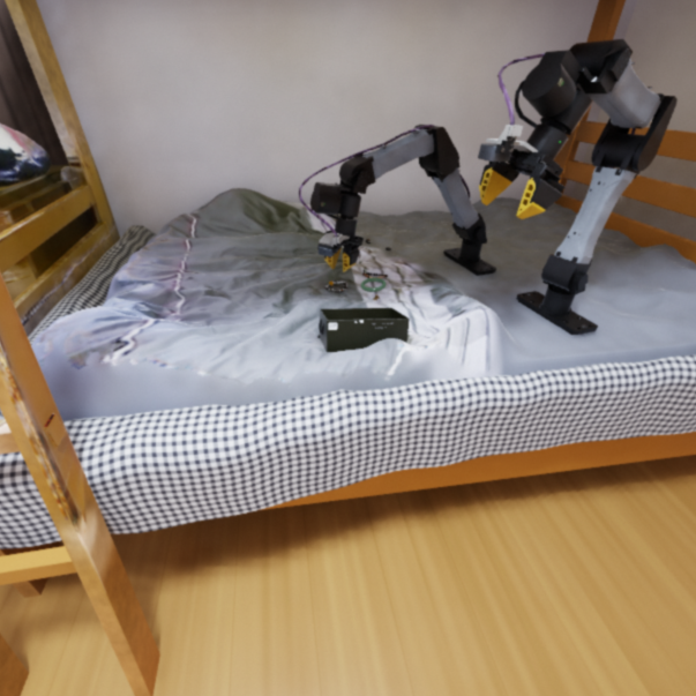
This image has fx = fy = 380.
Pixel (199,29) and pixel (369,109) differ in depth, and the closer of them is pixel (199,29).
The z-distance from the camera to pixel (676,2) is 1.4 meters.
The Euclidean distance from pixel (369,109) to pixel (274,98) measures 0.4 meters.
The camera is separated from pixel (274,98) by 1.5 meters.
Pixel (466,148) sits 1.7 meters from the camera.
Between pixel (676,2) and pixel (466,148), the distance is 0.8 meters.
